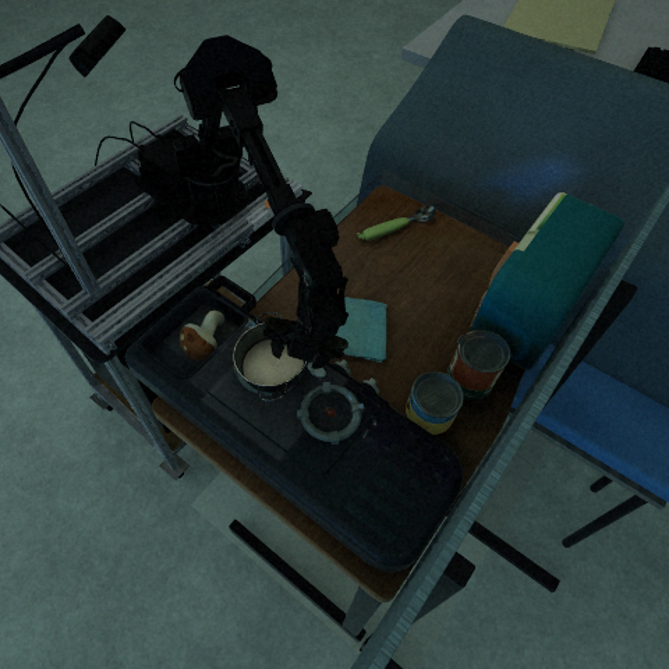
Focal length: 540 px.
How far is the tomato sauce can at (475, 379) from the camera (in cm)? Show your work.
Physical size ≈ 6.2 cm
Edges: (449, 366), (491, 387)
Apparent size = √((491 - 449)² + (387 - 366)²) = 47 px
Distance = focal length · physical size / apparent size = 540 · 6.2 / 47 = 71.2 cm
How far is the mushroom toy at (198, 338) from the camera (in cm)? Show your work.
Physical size ≈ 7.9 cm
Edges: (185, 352), (222, 315)
Apparent size = √((222 - 185)² + (352 - 315)²) = 52 px
Distance = focal length · physical size / apparent size = 540 · 7.9 / 52 = 82.0 cm
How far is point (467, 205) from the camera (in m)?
1.004
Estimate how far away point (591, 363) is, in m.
1.013
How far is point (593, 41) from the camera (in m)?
1.204
